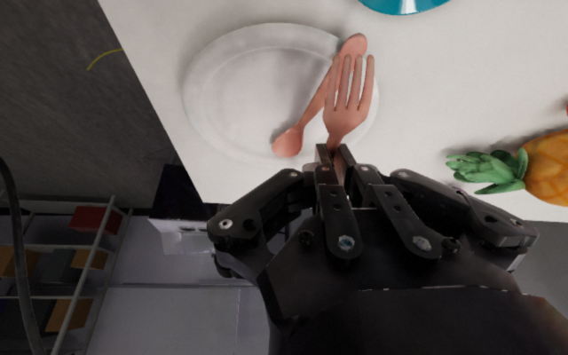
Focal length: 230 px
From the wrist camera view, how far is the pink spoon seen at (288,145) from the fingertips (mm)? 104
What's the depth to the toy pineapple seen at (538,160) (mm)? 245
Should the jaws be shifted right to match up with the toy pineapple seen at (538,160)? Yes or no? yes
